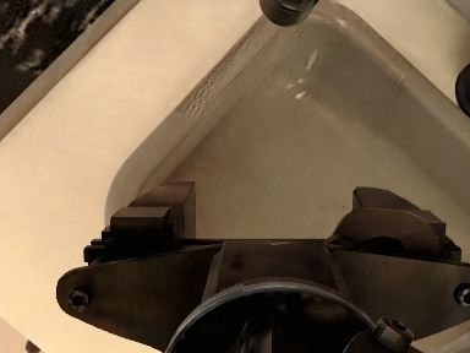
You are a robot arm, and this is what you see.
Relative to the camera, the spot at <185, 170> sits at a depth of 14 inches.
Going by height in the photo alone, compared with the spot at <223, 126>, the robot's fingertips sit lower.
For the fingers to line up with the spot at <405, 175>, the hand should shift 3 inches right.
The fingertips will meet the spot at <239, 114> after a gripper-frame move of 1 inch left, 1 inch up and 6 inches forward.
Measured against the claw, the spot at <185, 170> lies left.
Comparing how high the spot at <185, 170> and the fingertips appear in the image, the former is higher.
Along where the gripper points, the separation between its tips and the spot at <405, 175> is 7 inches.
